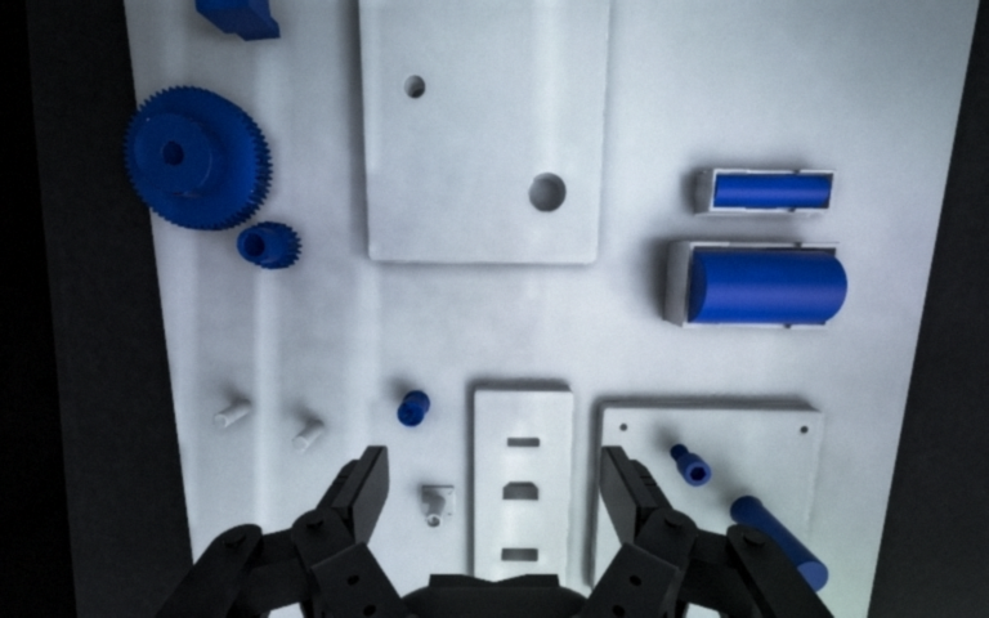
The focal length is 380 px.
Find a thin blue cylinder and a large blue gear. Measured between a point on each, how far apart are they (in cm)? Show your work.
Thin blue cylinder: at (799, 189), depth ≈ 16.8 cm
Large blue gear: at (189, 159), depth ≈ 16.3 cm
Gap in the image plane ≈ 26.5 cm
Depth gap = 16.8 - 16.3 = 0.5 cm
Total distance = √(gap in the image plane² + depth gap²) = √(26.5² + 0.5²) = 26.5 cm
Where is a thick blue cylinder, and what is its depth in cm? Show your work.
Pixel: (721, 285)
Edge pixels: (767, 323), (768, 251)
Apparent size = √((768 - 767)² + (323 - 251)²) = 72 px
Physical size ≈ 3.1 cm
Distance from the camera = focal length · physical size / apparent size = 380 · 3.1 / 72 = 16.4 cm
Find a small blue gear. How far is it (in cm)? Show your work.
Pixel: (255, 240)
Edge pixels: (269, 221), (269, 269)
Apparent size = 269 - 221 = 48 px
Physical size ≈ 2.2 cm
Distance from the camera = focal length · physical size / apparent size = 380 · 2.2 / 48 = 17.4 cm
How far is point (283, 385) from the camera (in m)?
0.200
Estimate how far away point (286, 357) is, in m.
0.197
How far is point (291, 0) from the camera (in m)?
0.172
